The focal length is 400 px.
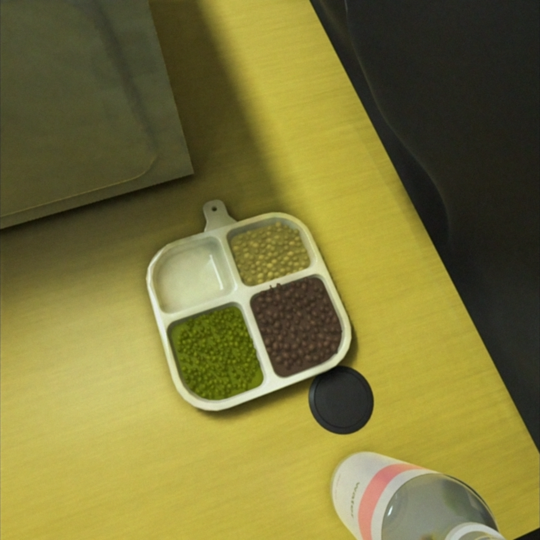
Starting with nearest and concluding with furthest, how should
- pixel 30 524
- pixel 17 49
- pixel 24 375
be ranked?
pixel 17 49 → pixel 30 524 → pixel 24 375

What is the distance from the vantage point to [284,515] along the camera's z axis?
13.06 inches

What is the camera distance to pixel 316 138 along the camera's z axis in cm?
46.4

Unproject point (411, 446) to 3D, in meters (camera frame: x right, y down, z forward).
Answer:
(0.126, 0.158, 0.354)

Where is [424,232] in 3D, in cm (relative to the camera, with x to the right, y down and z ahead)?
(16.7, -4.1, 42.8)

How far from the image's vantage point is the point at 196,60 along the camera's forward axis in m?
0.496

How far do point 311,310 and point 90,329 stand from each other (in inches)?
8.28

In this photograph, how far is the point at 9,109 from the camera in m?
0.270

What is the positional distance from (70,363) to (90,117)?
21.7 cm

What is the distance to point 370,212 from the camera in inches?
17.07

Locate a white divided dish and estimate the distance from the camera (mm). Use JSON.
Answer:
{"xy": [185, 291], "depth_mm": 390}

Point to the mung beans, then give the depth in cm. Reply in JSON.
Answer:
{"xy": [221, 359], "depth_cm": 35.7}

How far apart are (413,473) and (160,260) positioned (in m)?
0.277

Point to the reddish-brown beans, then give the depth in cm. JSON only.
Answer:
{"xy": [292, 312], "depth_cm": 37.6}

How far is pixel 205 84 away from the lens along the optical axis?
0.484 metres

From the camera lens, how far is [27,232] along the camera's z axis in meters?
0.408

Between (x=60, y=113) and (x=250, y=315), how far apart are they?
0.220 metres

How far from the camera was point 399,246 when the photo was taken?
42.1cm

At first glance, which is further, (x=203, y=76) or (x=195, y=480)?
(x=203, y=76)

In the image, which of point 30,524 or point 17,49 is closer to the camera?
point 17,49
